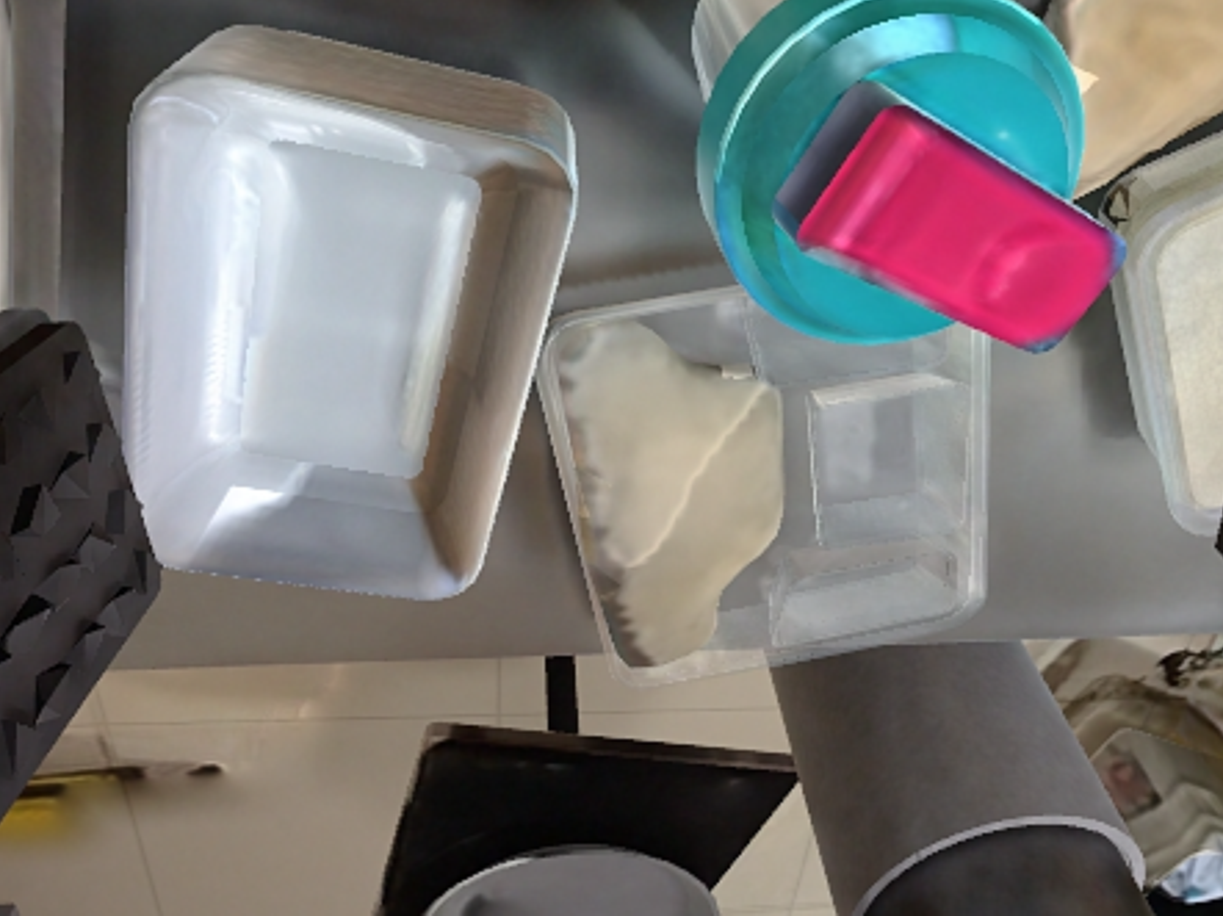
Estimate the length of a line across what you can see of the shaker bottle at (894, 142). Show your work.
Physical size ≈ 9.3 cm
Edge pixels: (700, 133), (1084, 151)
Apparent size = √((1084 − 700)² + (151 − 133)²) = 384 px
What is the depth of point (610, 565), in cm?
42.5
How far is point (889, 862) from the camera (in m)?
0.552
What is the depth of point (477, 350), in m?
0.329
